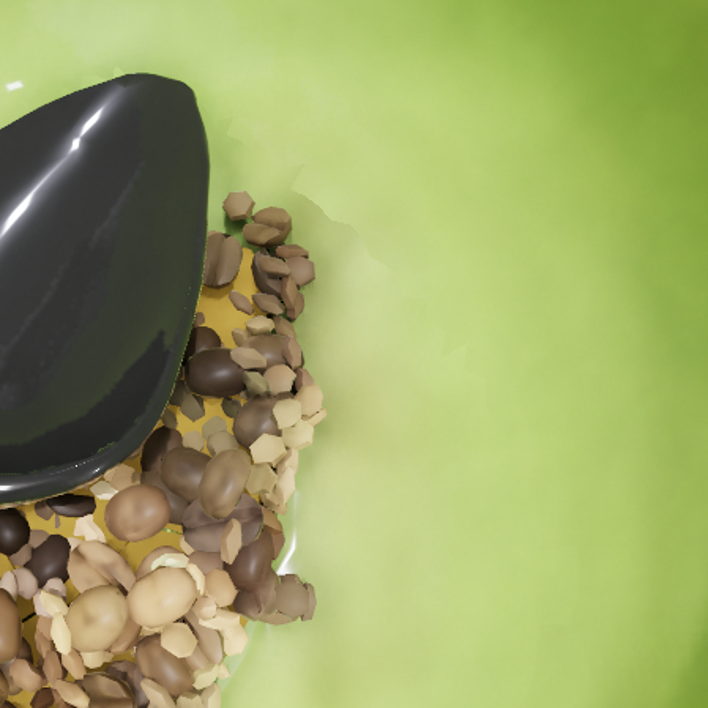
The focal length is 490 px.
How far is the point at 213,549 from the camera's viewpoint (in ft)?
0.204

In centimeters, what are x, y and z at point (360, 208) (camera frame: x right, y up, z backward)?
(0.1, 2.4, -7.9)

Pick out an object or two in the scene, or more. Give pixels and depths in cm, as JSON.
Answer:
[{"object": "black spoon", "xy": [54, 290], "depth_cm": 6.2}]

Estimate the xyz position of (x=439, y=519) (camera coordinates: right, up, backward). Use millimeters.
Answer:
(12, -23, -66)

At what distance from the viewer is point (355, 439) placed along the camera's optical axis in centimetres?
7.6

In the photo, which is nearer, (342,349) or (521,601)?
(521,601)

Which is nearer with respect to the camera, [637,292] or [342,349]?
[637,292]

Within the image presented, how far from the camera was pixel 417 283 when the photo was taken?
7.5 centimetres

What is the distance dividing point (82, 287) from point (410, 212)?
0.051 m

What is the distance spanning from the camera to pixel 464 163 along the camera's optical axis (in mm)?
68

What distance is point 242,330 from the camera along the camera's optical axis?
0.263 feet

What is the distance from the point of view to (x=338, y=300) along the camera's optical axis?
3.18 inches

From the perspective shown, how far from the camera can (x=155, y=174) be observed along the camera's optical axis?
0.070 metres

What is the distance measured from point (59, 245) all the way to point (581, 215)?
2.94 inches

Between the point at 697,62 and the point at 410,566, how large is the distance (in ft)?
0.246

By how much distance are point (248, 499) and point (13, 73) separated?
0.093m

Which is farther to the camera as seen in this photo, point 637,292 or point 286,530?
point 286,530

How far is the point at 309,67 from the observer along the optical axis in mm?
74
